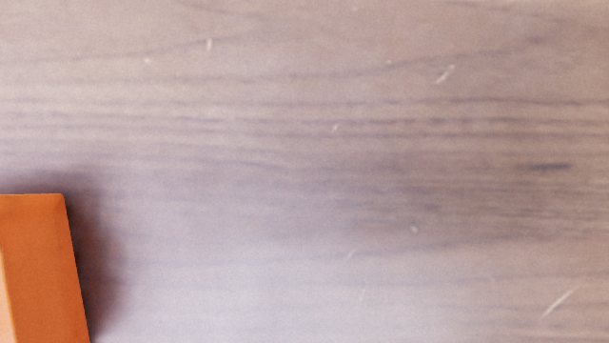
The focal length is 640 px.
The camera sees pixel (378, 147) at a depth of 22.2 cm.
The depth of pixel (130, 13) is 22.3 cm.
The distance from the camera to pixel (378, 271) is 22.1 cm.
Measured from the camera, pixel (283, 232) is 22.1 cm away.
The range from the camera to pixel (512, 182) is 22.2 cm.
